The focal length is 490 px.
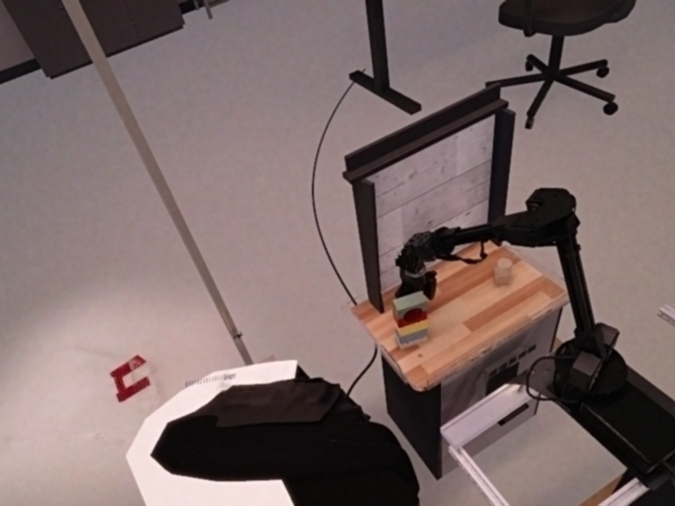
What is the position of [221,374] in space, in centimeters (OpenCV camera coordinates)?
(-26.6, 28.0, 111.7)

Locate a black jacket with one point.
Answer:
(313, 417)

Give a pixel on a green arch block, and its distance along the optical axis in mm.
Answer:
[407, 301], 960 mm

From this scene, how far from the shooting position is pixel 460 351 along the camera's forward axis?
101.8 cm

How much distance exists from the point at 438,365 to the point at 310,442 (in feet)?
0.964

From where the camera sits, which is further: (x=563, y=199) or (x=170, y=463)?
(x=170, y=463)

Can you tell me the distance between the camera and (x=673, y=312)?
3.359 feet

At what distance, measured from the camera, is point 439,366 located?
1000 mm

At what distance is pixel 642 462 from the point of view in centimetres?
76.5

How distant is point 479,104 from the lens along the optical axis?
962 millimetres

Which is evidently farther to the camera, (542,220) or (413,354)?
(413,354)

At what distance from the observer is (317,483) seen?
92.0cm

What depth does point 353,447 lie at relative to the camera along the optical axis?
923mm

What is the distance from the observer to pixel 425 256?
2.887ft

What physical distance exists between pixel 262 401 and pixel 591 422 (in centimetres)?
59.5

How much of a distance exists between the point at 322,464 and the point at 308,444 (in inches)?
1.74

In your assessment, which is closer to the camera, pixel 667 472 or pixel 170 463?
pixel 667 472

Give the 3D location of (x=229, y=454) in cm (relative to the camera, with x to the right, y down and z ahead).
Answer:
(-21.1, 39.5, 95.1)

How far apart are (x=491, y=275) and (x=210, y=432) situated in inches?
27.64
